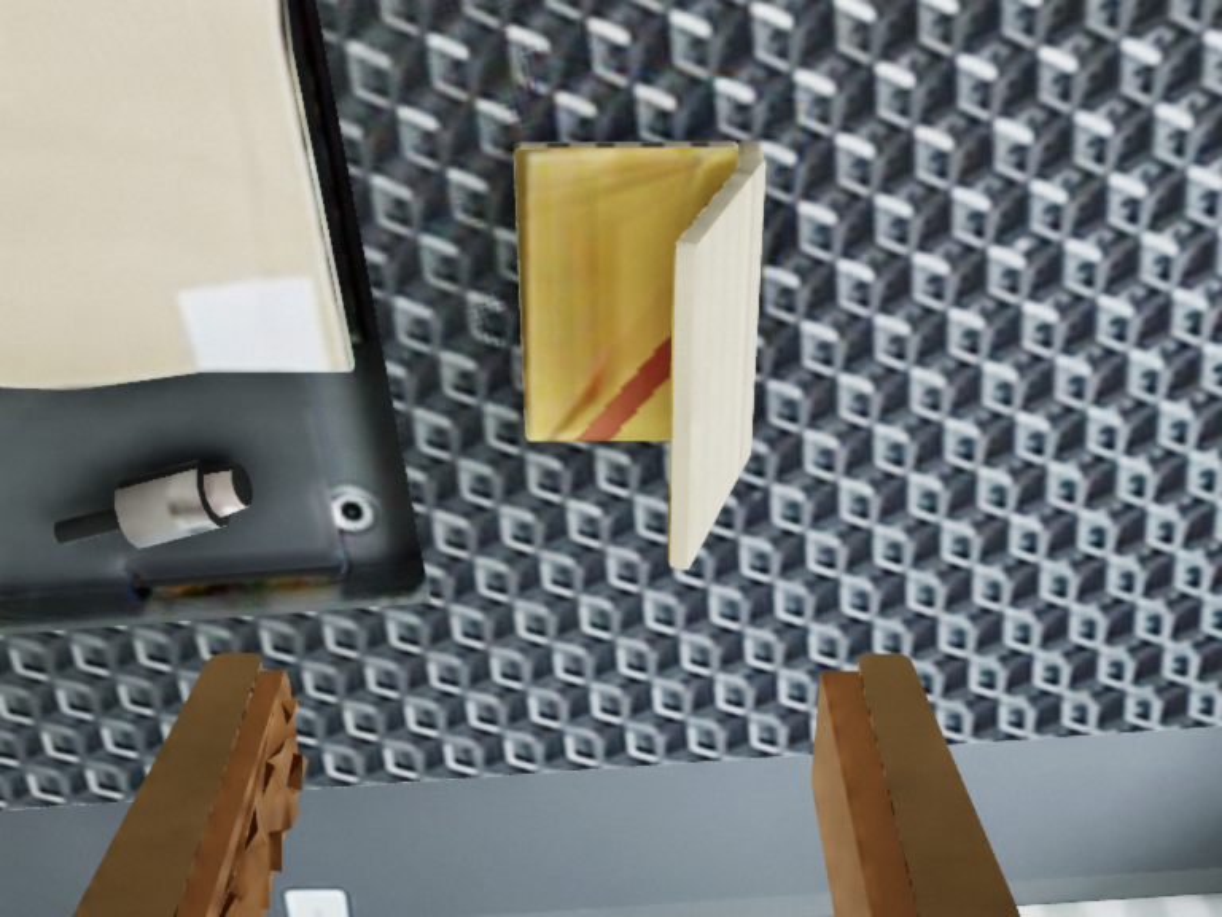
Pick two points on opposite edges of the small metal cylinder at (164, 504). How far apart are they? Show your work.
True size ≈ 2.7 cm
Edge pixels: (54, 534), (251, 482)
Size in pixels = √((251 - 54)² + (534 - 482)²) = 204 px
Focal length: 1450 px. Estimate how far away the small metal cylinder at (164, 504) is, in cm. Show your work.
Depth = focal length · true size / size in pixels = 1450 · 2.7 / 204 = 19.2 cm
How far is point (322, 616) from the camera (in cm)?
19.7
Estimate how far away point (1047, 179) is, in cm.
16.5
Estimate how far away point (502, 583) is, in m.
0.194
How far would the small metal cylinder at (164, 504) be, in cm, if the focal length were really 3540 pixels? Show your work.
Depth = focal length · true size / size in pixels = 3540 · 2.7 / 204 = 46.9 cm
